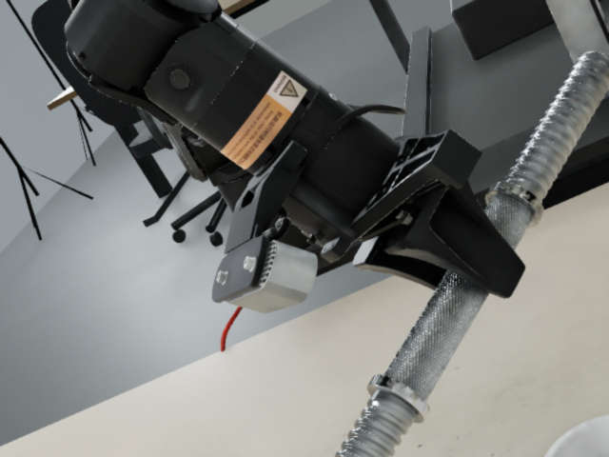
Along the camera's viewing axis, the silver dumbbell bar seen at (x=386, y=421) is 18.6 inches out.
Measured from the camera, the closer of point (x=556, y=381) and point (x=202, y=16) is point (x=202, y=16).
Measured from the camera, point (x=581, y=373) is 22.4 inches away.
Measured point to point, the silver dumbbell bar seen at (x=386, y=421) and point (x=581, y=373) are 6.2 inches apart.
